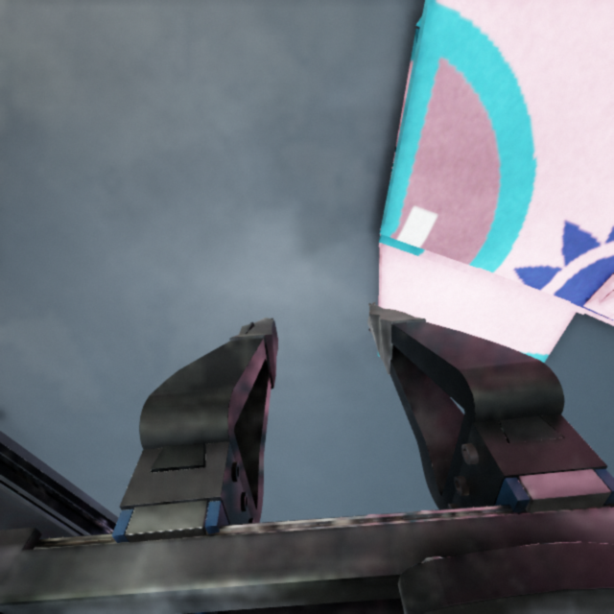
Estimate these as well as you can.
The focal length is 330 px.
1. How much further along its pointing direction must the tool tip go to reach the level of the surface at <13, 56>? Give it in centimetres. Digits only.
7.4
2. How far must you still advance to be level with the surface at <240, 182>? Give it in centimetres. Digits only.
5.7
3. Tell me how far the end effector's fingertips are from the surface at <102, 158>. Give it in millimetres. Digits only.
142
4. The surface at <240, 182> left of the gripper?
Yes.
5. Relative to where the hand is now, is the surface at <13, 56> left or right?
left
